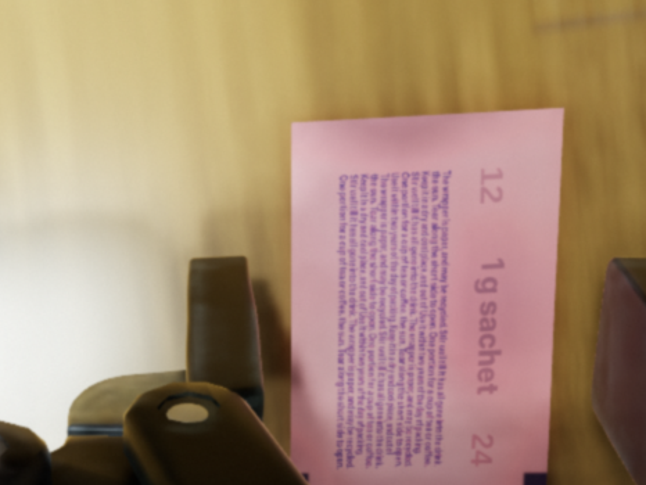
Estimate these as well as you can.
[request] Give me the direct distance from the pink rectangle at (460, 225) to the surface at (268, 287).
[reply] ~1.0 in
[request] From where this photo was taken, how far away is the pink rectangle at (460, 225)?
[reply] ~6.9 in
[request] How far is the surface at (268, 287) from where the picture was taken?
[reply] ~7.0 in
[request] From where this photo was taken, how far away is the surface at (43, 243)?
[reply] ~6.8 in
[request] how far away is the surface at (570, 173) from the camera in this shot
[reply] ~7.1 in
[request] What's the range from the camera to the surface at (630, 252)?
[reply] ~7.1 in
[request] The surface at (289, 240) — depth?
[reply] ~7.0 in
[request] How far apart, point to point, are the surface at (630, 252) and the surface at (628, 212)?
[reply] ~0.2 in
